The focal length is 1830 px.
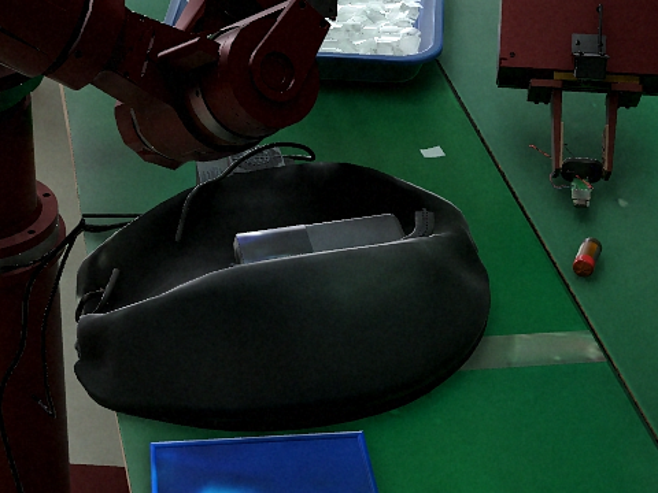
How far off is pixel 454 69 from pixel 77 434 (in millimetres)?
977

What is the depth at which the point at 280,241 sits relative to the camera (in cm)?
130.9

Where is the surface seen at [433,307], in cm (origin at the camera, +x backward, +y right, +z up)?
(-125.0, 7.1, -4.2)

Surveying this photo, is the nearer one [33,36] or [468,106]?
[33,36]

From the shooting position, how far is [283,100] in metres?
1.073

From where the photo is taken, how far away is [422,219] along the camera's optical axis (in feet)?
4.335

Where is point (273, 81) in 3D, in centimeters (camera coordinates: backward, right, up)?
(-107.5, -3.3, 9.7)

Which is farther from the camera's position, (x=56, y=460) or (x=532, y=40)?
(x=56, y=460)

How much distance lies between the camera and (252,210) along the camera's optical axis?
4.441 feet

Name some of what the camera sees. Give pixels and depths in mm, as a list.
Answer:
- black bag [217, 325]: 1215 mm
- battery [588, 263]: 1370 mm

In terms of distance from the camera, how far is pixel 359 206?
1.352m

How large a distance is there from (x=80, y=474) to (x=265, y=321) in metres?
0.853

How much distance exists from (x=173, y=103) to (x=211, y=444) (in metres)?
0.231

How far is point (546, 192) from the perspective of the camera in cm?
148.7

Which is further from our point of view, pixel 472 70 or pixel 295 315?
pixel 472 70

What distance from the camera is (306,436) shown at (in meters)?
1.191

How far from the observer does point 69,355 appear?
2593 mm

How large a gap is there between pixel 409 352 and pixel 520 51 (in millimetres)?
355
